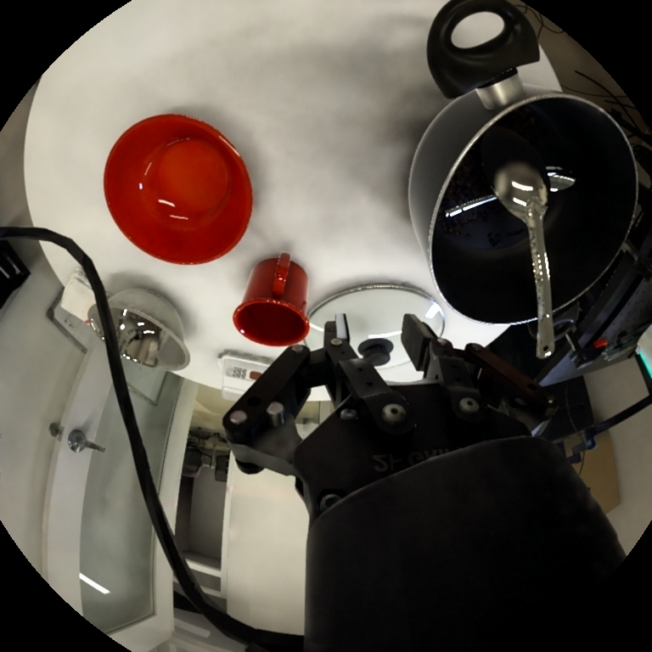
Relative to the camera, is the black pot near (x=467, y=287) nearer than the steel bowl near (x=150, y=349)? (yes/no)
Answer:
yes
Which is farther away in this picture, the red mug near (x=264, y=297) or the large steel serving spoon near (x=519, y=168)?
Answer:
The red mug, I'd say.
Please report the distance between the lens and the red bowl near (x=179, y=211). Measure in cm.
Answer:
It's about 25.1 centimetres away.
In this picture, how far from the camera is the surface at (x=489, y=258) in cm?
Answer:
That's 29.3 centimetres.
